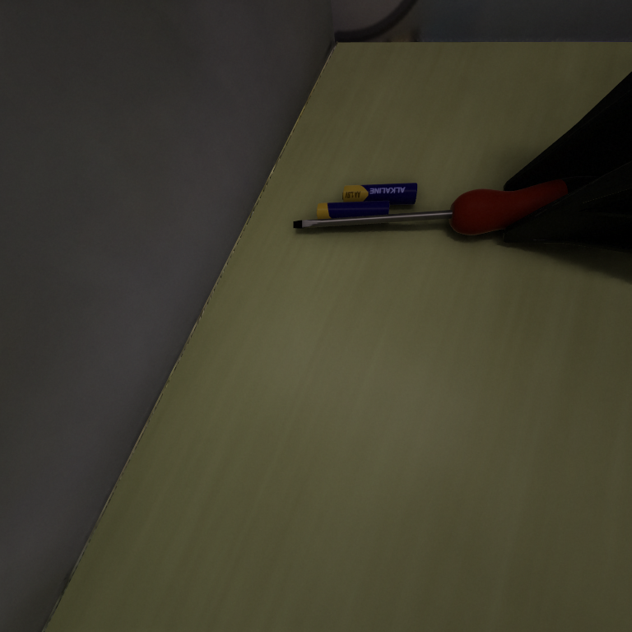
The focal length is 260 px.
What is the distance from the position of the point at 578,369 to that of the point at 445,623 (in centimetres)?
13.9

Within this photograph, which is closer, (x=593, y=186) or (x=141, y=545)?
(x=593, y=186)

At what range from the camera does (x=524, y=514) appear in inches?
4.81

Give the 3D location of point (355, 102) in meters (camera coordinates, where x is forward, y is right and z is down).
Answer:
(0.221, 0.035, -0.185)

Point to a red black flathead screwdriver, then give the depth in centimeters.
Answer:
[484, 219], 14.6 centimeters

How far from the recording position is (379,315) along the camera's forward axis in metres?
0.16

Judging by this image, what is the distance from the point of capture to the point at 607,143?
12.7 cm

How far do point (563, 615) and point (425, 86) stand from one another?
1.097ft

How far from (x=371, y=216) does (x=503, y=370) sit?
0.12m

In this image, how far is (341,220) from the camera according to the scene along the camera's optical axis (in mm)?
175

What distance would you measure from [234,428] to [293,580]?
0.08m

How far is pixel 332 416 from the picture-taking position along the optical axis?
0.15m

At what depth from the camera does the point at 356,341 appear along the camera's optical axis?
16.2cm

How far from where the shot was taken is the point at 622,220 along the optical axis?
0.12 metres

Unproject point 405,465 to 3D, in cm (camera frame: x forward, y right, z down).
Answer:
(13.7, 4.8, 8.0)

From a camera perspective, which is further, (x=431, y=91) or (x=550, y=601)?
(x=431, y=91)

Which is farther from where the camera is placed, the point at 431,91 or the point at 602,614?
the point at 431,91

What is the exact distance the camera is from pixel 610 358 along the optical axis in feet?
0.44
